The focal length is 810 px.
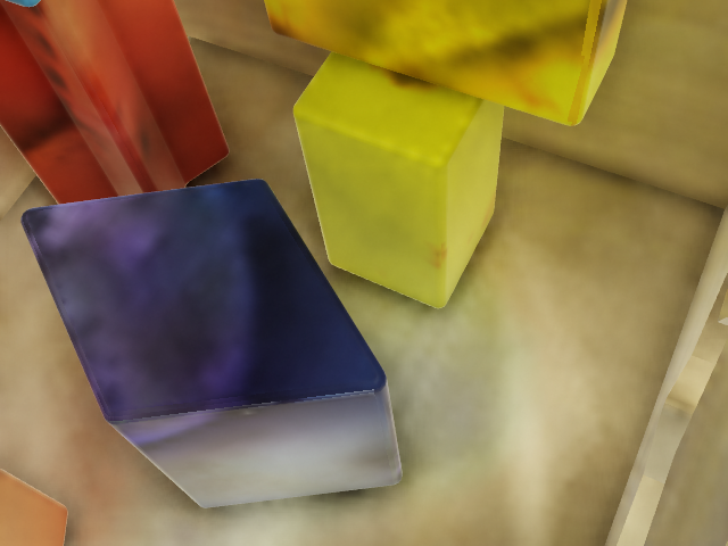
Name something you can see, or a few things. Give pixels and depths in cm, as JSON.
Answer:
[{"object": "dark blue block", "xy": [216, 348], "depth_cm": 8.8}, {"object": "yellow block", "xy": [411, 154], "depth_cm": 10.0}]

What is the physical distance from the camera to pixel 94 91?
0.113 m

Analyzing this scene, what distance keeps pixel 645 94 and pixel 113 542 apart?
106mm

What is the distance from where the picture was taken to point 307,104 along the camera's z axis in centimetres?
10.5

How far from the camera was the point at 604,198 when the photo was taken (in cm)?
14.2

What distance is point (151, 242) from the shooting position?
9.5 centimetres

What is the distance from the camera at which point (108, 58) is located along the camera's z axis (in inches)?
4.52

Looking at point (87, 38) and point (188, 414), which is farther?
point (87, 38)

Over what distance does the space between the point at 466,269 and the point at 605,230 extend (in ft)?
0.081

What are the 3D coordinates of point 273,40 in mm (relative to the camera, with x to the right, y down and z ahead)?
(-18, -45, 158)

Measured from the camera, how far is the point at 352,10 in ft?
0.327

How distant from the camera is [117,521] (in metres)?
0.122

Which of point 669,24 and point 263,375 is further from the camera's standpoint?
point 669,24

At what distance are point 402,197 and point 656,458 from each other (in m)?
0.046

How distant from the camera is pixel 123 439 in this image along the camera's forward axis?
12.9 cm

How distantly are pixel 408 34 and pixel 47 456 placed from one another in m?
0.086

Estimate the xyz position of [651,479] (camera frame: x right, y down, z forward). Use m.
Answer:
(0.034, 0.025, 0.097)

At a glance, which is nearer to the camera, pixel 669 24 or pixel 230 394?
pixel 230 394
